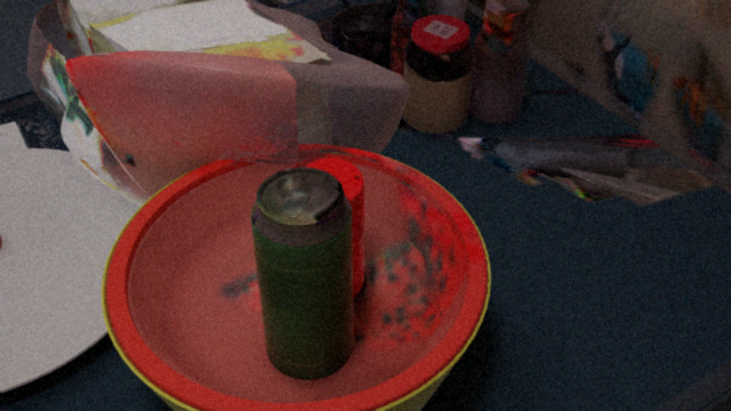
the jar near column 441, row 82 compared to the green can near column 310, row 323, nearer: The green can
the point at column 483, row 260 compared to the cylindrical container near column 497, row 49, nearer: The point at column 483, row 260
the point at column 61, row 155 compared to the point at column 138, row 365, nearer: The point at column 138, row 365
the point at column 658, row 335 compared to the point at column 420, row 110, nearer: The point at column 658, row 335
